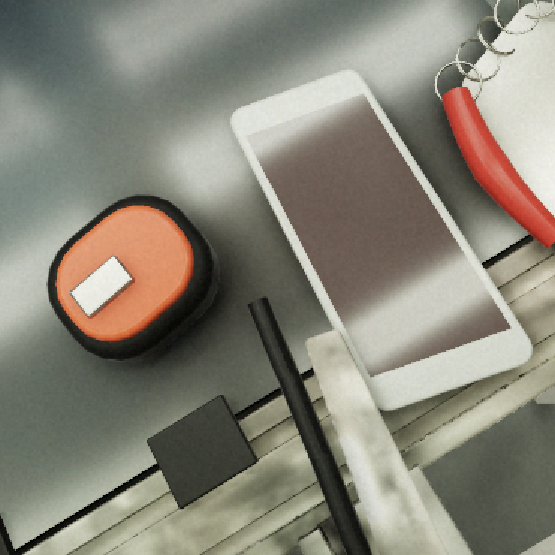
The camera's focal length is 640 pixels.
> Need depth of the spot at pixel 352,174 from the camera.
Around 30.6 cm.
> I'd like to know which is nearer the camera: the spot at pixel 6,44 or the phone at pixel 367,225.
Looks like the phone at pixel 367,225.
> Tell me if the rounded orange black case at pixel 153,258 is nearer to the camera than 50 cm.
yes
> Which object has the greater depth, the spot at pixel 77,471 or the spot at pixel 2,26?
The spot at pixel 2,26 lies farther out.
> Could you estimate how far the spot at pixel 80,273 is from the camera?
I'd say 28.8 cm.
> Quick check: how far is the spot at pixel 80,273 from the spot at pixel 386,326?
Approximately 14.0 cm.
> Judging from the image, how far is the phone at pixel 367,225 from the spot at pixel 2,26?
The distance is about 23.7 cm.
